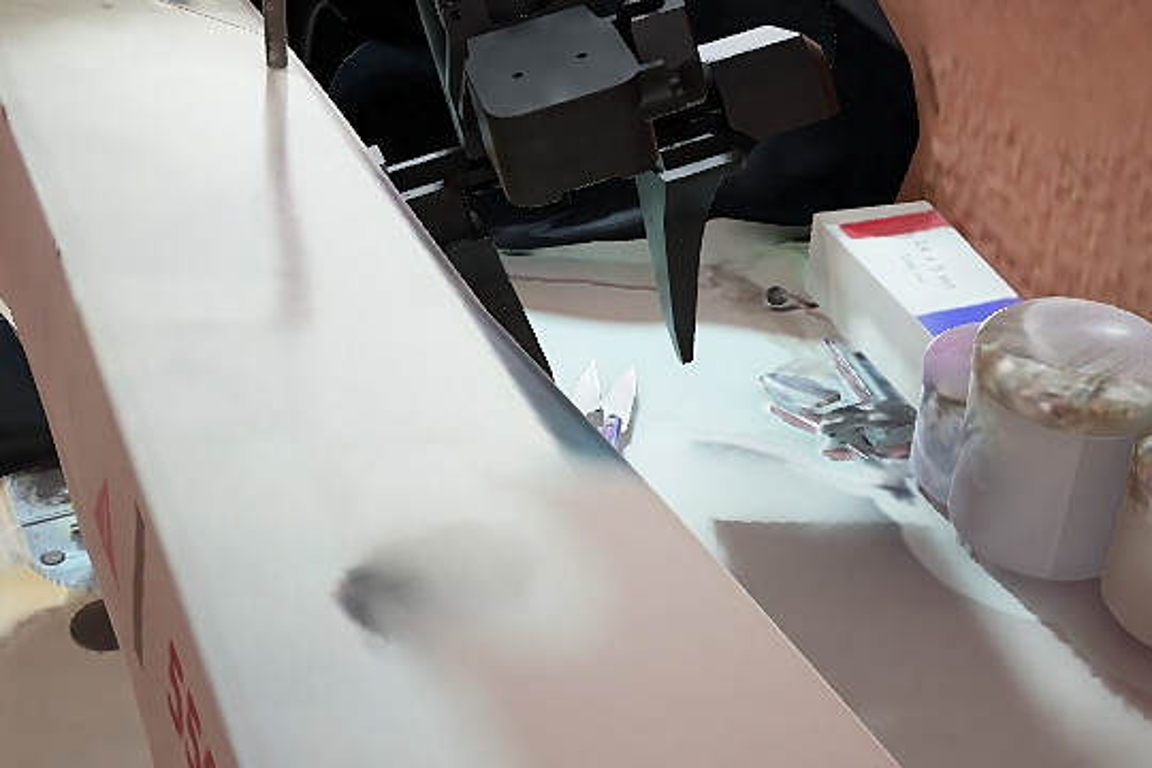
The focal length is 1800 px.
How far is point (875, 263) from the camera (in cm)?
71.6
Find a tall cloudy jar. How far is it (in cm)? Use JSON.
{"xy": [1091, 400], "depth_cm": 57.8}
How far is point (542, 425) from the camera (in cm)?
31.2
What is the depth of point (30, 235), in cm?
38.2
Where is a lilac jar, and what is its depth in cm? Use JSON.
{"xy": [952, 346], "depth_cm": 63.9}
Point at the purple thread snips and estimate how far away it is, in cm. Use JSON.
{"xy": [589, 397], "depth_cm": 68.5}
